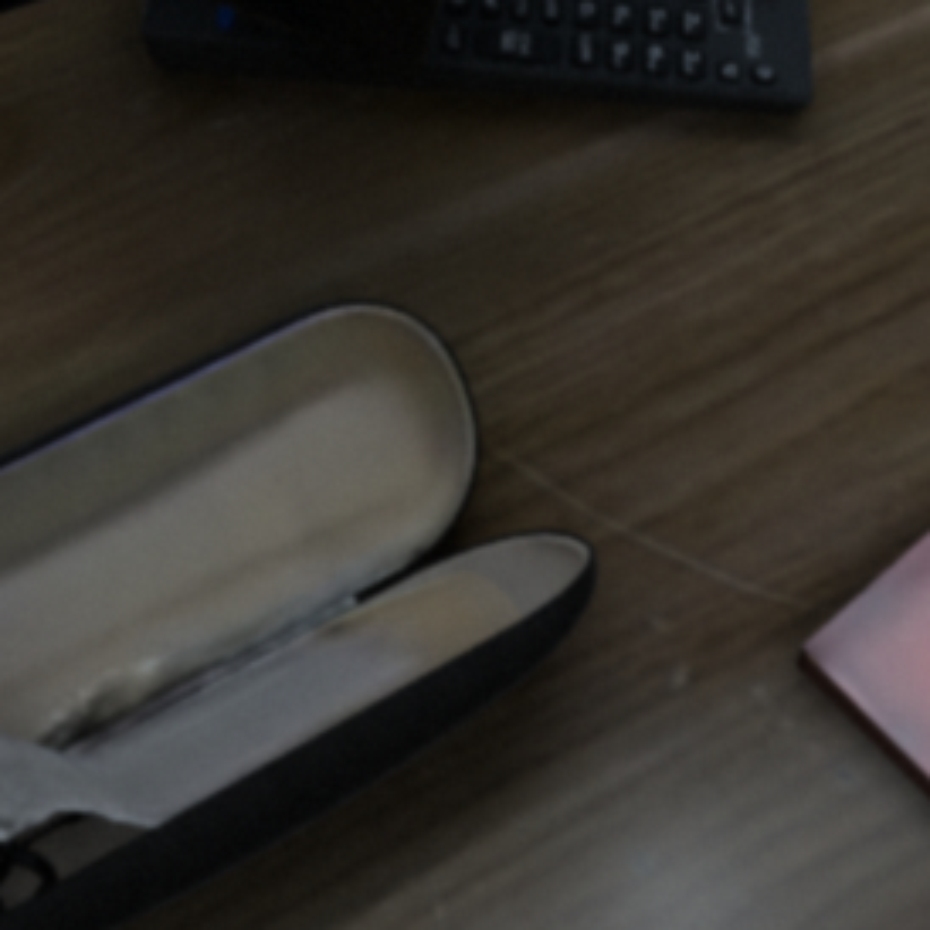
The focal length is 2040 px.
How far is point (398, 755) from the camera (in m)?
0.364
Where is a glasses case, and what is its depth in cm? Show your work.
Position in the image: (242, 442)
Edge pixels: (30, 440), (243, 865)
Span in the image = √((243 - 30)² + (865 - 440)²) = 475 px
Physical span ≈ 9.0 cm
Distance = focal length · physical span / span in the image = 2040 · 9.0 / 475 = 38.7 cm
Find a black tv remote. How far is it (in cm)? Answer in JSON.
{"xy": [551, 52], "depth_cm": 49.8}
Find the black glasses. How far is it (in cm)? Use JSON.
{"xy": [1, 857], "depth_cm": 36.2}
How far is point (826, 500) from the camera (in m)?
0.443
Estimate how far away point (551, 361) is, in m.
0.466
